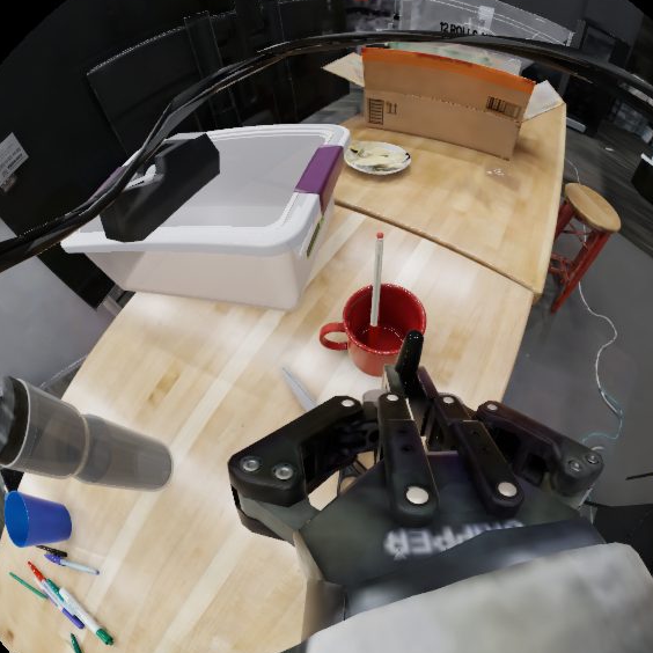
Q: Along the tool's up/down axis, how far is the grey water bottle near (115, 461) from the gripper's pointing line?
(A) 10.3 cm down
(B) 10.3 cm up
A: A
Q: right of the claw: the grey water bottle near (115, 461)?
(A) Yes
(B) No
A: B
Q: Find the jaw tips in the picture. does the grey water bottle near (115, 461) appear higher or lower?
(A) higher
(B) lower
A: B
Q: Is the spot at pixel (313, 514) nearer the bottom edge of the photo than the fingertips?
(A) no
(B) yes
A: B
